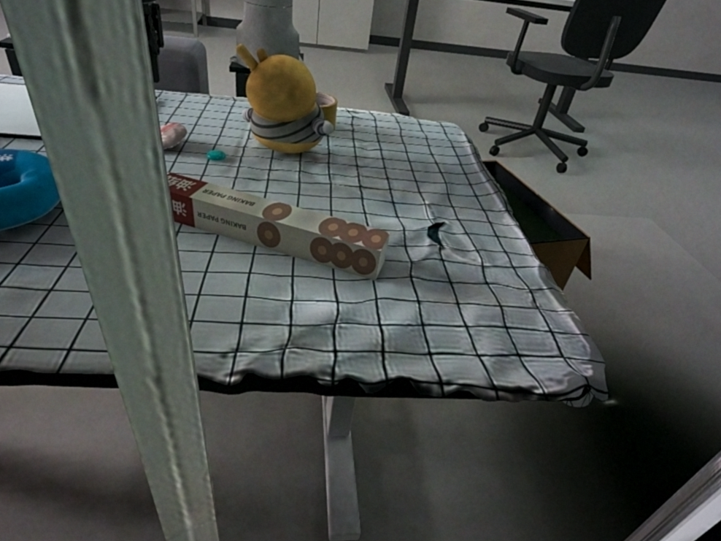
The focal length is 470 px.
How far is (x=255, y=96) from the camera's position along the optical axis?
2.264 ft

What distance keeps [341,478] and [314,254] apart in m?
0.64

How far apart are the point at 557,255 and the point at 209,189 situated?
1.00 meters

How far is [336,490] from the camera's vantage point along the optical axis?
0.96m

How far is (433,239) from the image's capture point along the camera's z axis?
2.050 ft

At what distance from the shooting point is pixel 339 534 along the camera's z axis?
0.90 meters

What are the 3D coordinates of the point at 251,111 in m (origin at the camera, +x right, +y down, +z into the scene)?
(-0.174, -0.253, 0.740)

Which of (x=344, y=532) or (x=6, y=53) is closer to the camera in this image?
(x=344, y=532)

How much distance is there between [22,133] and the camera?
70.3cm

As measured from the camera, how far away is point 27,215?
513 millimetres

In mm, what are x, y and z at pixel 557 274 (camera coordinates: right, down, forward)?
(554, 12, 1314)

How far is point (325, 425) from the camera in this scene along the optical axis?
1.08 m

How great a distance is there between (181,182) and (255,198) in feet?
0.32

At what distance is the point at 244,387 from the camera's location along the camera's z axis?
1.376 ft

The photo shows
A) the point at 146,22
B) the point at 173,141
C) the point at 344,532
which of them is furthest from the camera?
the point at 344,532

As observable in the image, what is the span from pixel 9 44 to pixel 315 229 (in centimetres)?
99.8

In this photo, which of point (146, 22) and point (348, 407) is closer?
point (146, 22)
